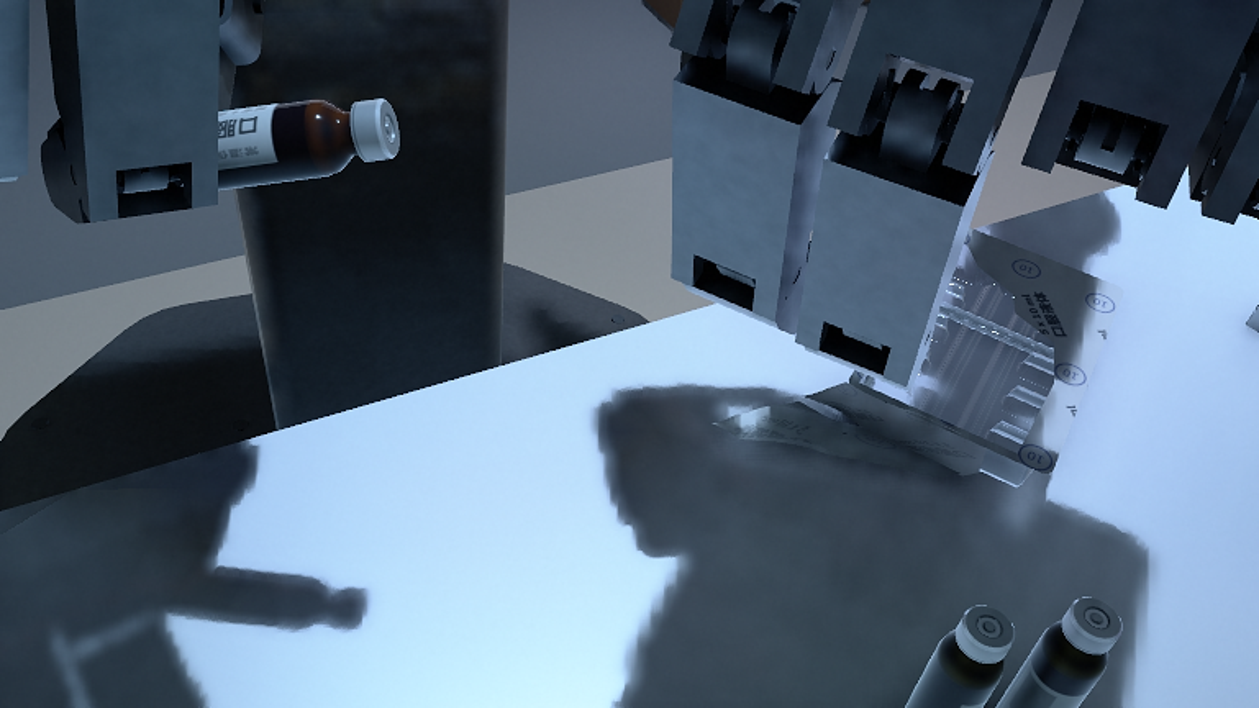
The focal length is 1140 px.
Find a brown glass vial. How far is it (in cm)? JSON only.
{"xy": [322, 141], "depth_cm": 25.8}
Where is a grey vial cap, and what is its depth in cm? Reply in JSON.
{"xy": [376, 117], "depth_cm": 25.7}
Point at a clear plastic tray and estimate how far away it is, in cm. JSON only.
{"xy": [961, 379], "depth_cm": 45.2}
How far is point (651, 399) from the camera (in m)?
0.43
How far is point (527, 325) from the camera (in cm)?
104.6
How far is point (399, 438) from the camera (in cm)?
40.3
